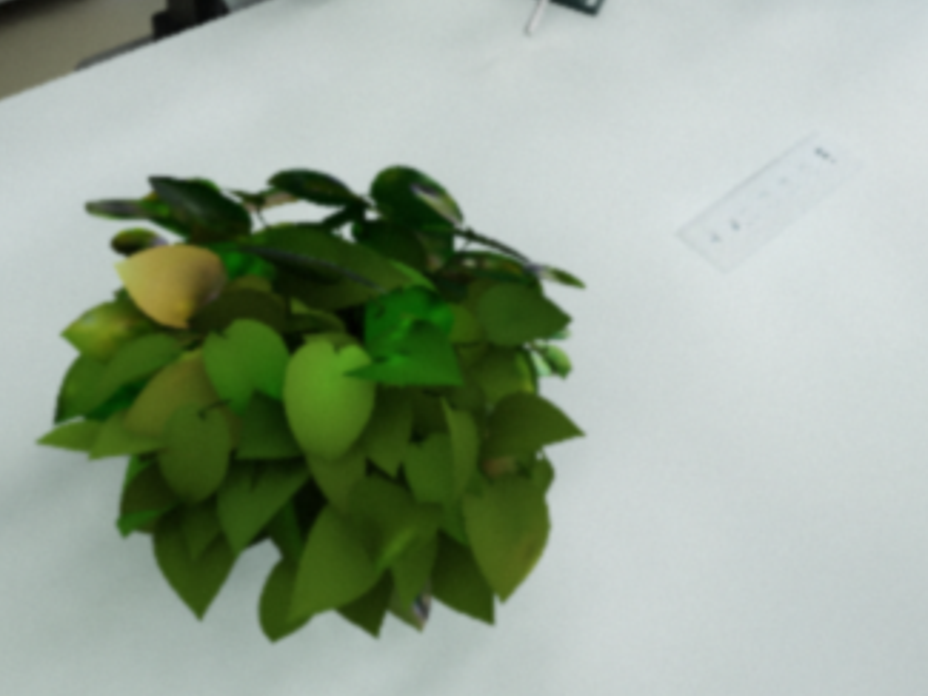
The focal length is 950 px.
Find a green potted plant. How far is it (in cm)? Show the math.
Position in the image: (284, 357)
Edge pixels: (57, 405), (556, 405)
Apparent size = 556 - 57 = 499 px
True size ≈ 29.3 cm
Distance = focal length × true size / apparent size = 950 × 29.3 / 499 = 55.8 cm
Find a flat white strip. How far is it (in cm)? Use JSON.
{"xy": [803, 186], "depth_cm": 107.0}
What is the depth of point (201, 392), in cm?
52.8
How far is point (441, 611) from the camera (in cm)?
70.1
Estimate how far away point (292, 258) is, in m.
0.55
